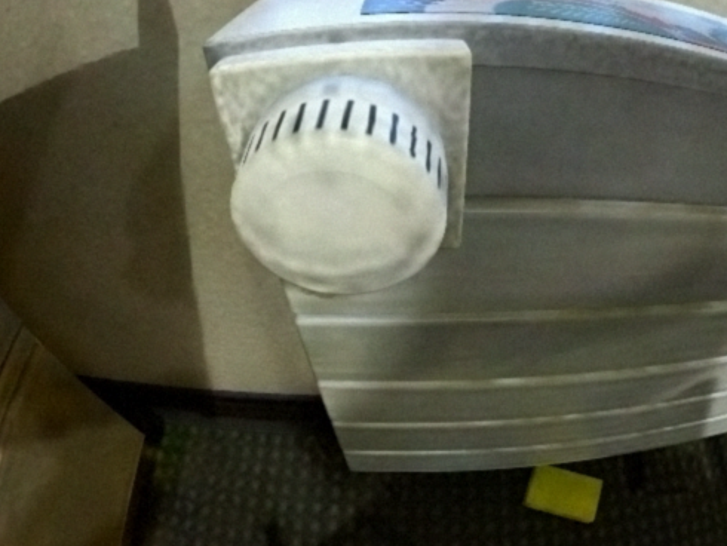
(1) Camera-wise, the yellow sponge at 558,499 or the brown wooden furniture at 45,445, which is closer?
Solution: brown wooden furniture
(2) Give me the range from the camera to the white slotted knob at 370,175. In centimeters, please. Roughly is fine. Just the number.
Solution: 10
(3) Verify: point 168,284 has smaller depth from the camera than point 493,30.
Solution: No.
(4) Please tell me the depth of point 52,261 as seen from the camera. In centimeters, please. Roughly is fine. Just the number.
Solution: 38
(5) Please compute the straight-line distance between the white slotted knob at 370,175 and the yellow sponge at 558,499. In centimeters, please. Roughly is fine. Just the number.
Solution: 61
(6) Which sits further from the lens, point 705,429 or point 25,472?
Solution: point 705,429
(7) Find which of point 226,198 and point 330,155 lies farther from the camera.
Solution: point 226,198
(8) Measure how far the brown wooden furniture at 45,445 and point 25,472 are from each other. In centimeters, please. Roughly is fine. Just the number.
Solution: 4
